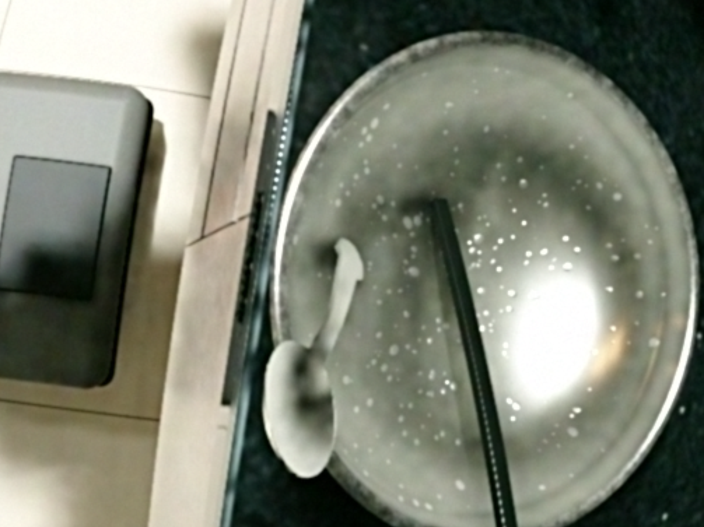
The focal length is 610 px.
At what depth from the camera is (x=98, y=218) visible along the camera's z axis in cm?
82.6

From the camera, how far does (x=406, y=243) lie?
10.09 inches

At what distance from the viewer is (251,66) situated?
570 millimetres

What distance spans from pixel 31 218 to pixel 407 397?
735 millimetres

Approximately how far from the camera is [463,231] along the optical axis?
10.47 inches

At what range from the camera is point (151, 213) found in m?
1.05

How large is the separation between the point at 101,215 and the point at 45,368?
0.24 metres

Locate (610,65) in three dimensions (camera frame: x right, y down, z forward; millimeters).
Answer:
(144, -113, 311)

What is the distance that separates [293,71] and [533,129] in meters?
0.10

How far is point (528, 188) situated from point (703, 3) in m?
0.23

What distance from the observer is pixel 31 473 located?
964 millimetres

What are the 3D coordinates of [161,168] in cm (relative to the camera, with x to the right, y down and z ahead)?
(-33.5, -17.7, 105.9)

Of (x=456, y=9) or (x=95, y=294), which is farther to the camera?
(x=95, y=294)

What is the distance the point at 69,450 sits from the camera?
990 millimetres

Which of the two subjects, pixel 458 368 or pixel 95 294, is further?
pixel 95 294

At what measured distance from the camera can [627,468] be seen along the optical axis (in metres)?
0.22

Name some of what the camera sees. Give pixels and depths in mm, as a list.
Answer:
- spoon [303, 413]: 168 mm
- black utensil [487, 428]: 212 mm

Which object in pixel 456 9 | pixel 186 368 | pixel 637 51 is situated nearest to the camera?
pixel 456 9
